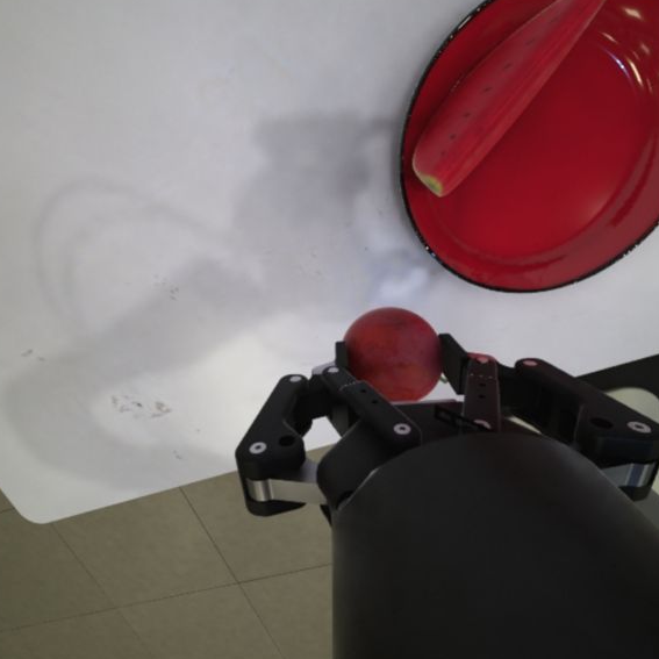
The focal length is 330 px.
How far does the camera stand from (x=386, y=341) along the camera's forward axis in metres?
0.180

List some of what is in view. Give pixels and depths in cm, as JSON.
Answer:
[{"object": "red watermelon slice", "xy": [534, 50], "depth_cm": 23.2}]

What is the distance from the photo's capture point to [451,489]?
64 mm

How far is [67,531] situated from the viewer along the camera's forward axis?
4.110 ft

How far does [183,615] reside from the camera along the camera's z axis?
135.7cm

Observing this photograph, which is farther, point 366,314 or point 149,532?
point 149,532

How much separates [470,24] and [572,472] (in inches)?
13.59

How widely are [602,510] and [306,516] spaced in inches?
50.40

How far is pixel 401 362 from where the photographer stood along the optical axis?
178 mm

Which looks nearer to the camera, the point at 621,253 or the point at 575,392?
the point at 575,392

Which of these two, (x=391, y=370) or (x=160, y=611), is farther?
(x=160, y=611)

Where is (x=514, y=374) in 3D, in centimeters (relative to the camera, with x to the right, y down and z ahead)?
(8.5, 2.1, 15.4)

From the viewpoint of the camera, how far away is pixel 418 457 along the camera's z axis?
0.245 feet

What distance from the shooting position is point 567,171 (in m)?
0.320

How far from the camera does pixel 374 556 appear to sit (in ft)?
0.207

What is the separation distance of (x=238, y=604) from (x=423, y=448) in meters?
1.706

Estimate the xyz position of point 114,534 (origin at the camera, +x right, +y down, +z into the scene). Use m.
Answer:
(-0.837, 0.797, 1.241)

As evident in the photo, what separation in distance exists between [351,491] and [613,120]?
0.398 m
